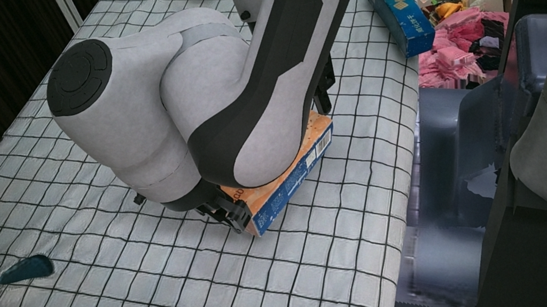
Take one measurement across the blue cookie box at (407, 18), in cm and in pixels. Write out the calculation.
Actual size ≈ 7.1 cm
Opposite edges: (389, 31), (421, 10)
Apparent size = √((421 − 389)² + (31 − 10)²) = 38 px
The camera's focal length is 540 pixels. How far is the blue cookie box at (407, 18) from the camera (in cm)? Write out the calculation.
Distance from the camera = focal length × actual size ÷ apparent size = 540 × 7.1 ÷ 38 = 100.9 cm
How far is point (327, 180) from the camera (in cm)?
83.9
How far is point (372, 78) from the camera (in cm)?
96.6
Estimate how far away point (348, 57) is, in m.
1.013
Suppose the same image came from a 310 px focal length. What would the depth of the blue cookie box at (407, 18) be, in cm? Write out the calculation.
Distance from the camera = focal length × actual size ÷ apparent size = 310 × 7.1 ÷ 38 = 57.9 cm
